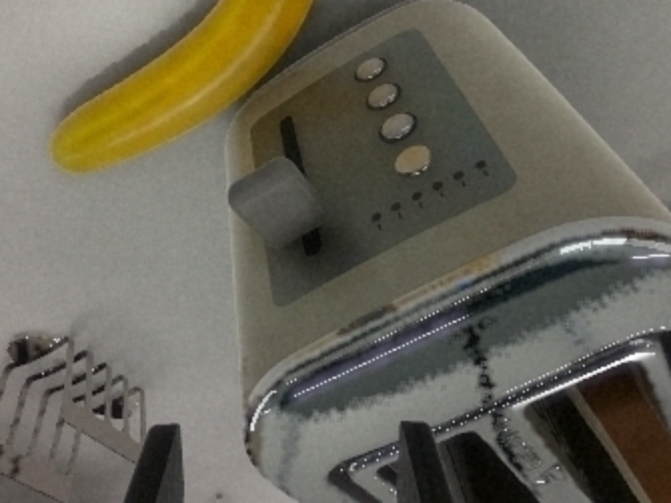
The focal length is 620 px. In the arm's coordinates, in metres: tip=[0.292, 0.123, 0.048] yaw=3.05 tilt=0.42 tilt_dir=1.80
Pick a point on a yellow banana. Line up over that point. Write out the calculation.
Yellow banana: at (251, 25)
Where the gripper would land: (261, 229)
Gap right in the picture: about 0.006 m
Gap up in the picture: about 0.024 m
Picture right, in the arm's axes = (cos(yaw), sin(yaw)) = (cos(3.05), sin(3.05)) = (-0.996, 0.091)
Picture up, in the arm's axes = (-sin(yaw), cos(yaw)) = (-0.091, -0.996)
Move = gap right * picture right + gap up * picture up = 0.006 * (-0.996, 0.091) + 0.024 * (-0.091, -0.996) = (-0.008, -0.023) m
Goal = tip + move = (0.292, 0.123) + (-0.008, -0.023) = (0.284, 0.100) m
Distance to move = sqrt((-0.008)^2 + (-0.023)^2) = 0.024 m
Lined up before the move (within 0.02 m)? 0.024 >= 0.02, so no
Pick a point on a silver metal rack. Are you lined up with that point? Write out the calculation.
Silver metal rack: at (39, 477)
Where the gripper would land: (261, 229)
Gap right in the picture: about -0.150 m
Gap up in the picture: about -0.274 m
Picture right, in the arm's axes = (cos(yaw), sin(yaw)) = (cos(3.05), sin(3.05)) = (-0.996, 0.091)
Picture up, in the arm's axes = (-sin(yaw), cos(yaw)) = (-0.091, -0.996)
Move = gap right * picture right + gap up * picture up = -0.150 * (-0.996, 0.091) + (-0.274) * (-0.091, -0.996) = (0.174, 0.259) m
Goal = tip + move = (0.292, 0.123) + (0.174, 0.259) = (0.466, 0.382) m
Distance to move = sqrt(0.174^2 + 0.259^2) = 0.312 m
Lined up (within 0.02 m)? 0.312 >= 0.02, so no
